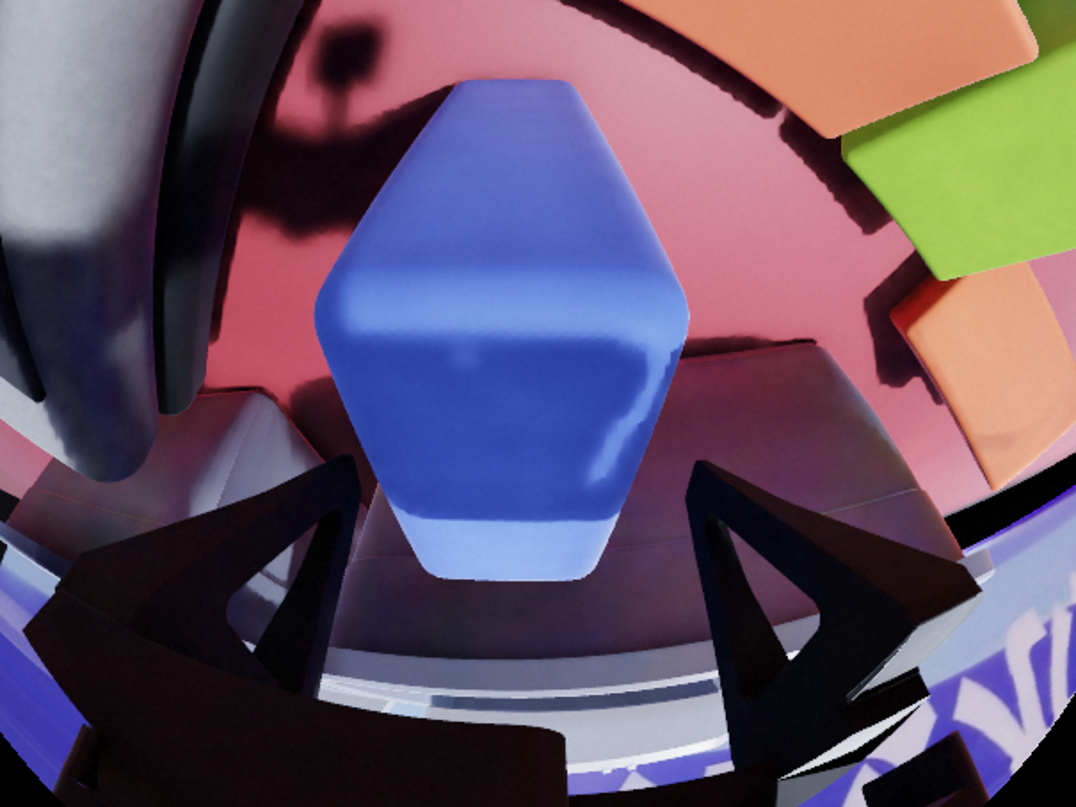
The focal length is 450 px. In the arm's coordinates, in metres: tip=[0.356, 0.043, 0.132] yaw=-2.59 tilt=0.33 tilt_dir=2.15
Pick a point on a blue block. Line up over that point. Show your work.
Blue block: at (511, 217)
Going straight down, the gripper lands at: (523, 163)
Error right in the picture: about -0.004 m
Error up in the picture: about 0.059 m, after correcting for the viewing angle (in raw pixels, the point is below the landing spot)
Picture right, in the arm's axes = (cos(yaw), sin(yaw)) = (cos(-2.59), sin(-2.59)) = (-0.852, -0.524)
Picture up, in the arm's axes = (-sin(yaw), cos(yaw)) = (0.524, -0.852)
Move = error right * picture right + error up * picture up = -0.004 * (-0.852, -0.524) + 0.059 * (0.524, -0.852) = (0.034, -0.048) m
Target = tip + move = (0.356, 0.043) + (0.034, -0.048) = (0.390, -0.005) m
Distance to move = sqrt(0.034^2 + (-0.048)^2) = 0.059 m
Already lined up (within 0.02 m)? 0.059 >= 0.02, so no
